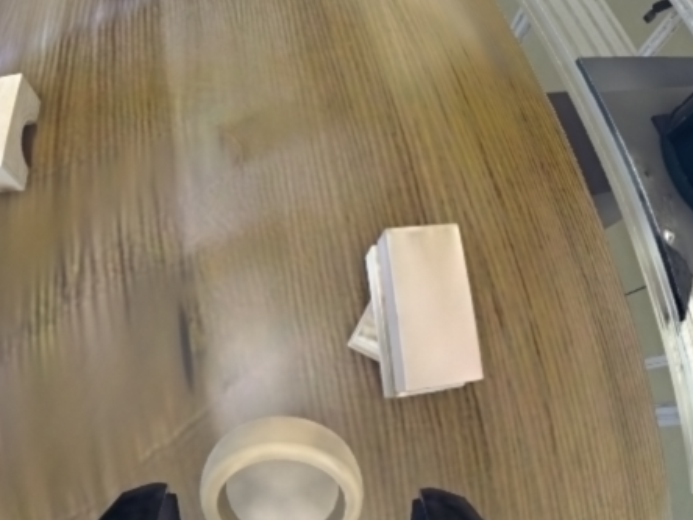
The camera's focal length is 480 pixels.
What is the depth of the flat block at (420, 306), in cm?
17.5
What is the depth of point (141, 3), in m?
0.296
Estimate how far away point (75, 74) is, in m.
0.270
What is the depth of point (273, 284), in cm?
22.3
